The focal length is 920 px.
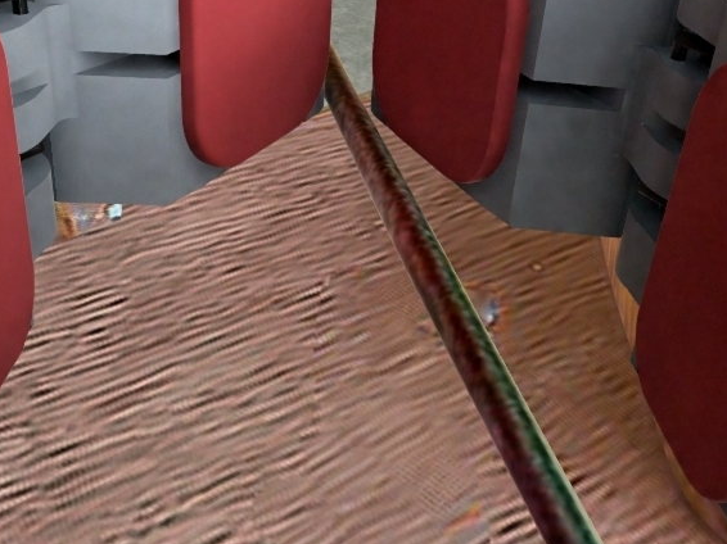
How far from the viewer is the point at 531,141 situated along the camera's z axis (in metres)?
0.103

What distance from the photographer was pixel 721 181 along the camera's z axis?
67 millimetres

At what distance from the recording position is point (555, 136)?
0.102 m

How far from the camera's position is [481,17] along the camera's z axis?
101mm

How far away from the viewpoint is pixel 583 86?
0.104 meters

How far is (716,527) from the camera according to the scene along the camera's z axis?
20.0 centimetres

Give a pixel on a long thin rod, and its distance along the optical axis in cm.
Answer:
[509,426], 9.1 cm

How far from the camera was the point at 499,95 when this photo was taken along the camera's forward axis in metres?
0.101

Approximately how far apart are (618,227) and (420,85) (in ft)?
0.100

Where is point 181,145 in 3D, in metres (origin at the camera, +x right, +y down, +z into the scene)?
(-0.021, -0.015, 0.105)

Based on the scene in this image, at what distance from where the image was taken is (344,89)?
135mm

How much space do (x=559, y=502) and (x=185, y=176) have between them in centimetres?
5.6

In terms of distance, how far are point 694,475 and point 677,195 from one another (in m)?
0.022

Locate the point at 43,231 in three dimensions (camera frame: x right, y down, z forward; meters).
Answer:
(-0.034, -0.004, 0.099)
